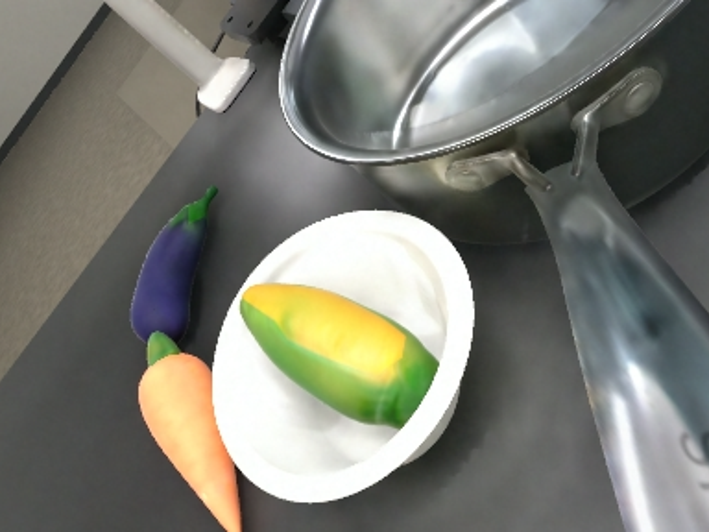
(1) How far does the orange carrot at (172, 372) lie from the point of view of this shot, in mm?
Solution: 267
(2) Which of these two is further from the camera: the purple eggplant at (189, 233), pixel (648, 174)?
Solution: purple eggplant at (189, 233)
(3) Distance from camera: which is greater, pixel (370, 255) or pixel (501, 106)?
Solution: pixel (501, 106)
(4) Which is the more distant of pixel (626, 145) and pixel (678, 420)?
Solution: pixel (626, 145)
